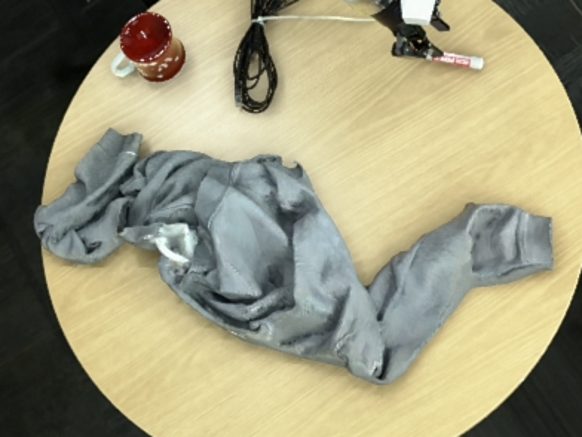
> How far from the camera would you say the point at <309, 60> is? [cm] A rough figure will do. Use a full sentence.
Relative to the camera, the point at <309, 60> sits at a depth of 188 cm.
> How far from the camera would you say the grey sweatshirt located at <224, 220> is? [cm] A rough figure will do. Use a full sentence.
Relative to the camera, the grey sweatshirt located at <224, 220> sits at a depth of 173 cm.
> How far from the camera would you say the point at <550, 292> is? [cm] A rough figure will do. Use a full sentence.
Relative to the camera, the point at <550, 292> sits at a depth of 171 cm.
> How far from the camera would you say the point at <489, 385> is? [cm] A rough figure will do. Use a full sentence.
Relative to the camera, the point at <489, 385> sits at a depth of 169 cm.
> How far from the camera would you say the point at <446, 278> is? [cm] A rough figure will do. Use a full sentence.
Relative to the camera, the point at <446, 278> sits at a depth of 171 cm.
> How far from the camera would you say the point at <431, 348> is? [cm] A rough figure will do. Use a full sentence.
Relative to the camera, the point at <431, 348> sits at a depth of 172 cm.
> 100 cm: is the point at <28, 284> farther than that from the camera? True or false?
true
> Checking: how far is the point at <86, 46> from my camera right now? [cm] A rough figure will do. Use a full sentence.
The point at <86, 46> appears at a camera distance of 283 cm.
